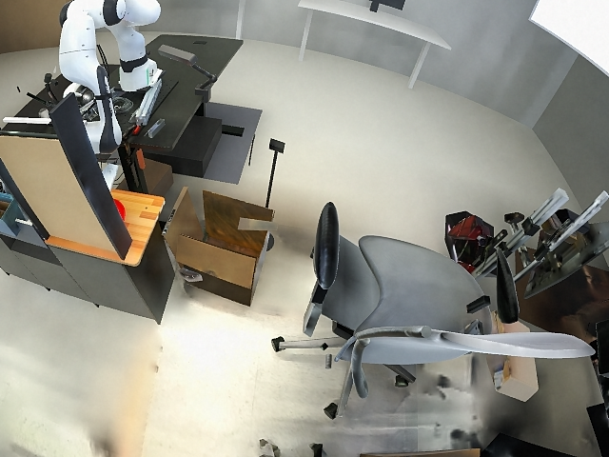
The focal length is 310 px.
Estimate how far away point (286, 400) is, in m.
1.224
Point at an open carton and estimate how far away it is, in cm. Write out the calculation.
Location: (220, 264)
Opposite edges: (163, 229), (264, 259)
Apparent size = sqrt((264 - 163)**2 + (259 - 229)**2) = 105 px
Real size ~ 44.1 cm
Distance = focal length * real size / apparent size = 310 * 44.1 / 105 = 130.2 cm
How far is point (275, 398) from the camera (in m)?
1.220
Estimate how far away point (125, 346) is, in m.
1.198
